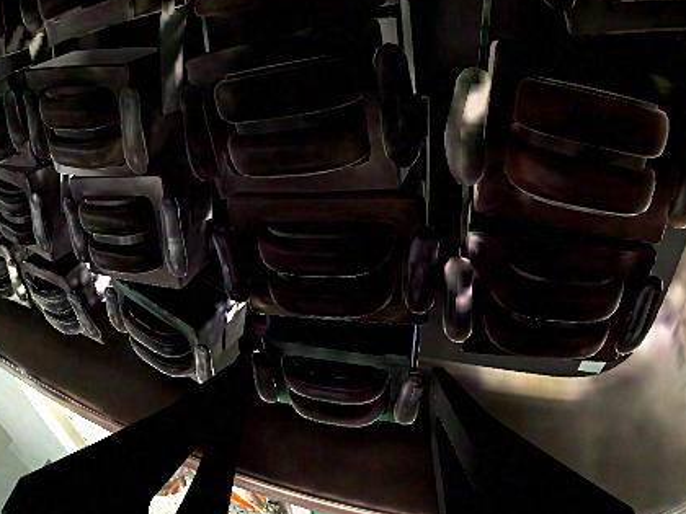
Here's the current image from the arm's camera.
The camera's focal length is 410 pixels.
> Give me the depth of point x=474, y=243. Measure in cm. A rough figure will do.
8 cm
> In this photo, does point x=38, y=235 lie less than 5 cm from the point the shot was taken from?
no
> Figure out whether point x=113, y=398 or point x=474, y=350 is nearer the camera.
point x=474, y=350
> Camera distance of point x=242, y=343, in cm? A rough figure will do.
15 cm
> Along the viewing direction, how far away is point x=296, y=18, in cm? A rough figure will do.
10 cm
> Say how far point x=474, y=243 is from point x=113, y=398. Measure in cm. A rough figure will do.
14 cm
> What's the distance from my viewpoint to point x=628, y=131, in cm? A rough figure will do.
6 cm
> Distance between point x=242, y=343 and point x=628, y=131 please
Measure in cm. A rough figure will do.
14 cm
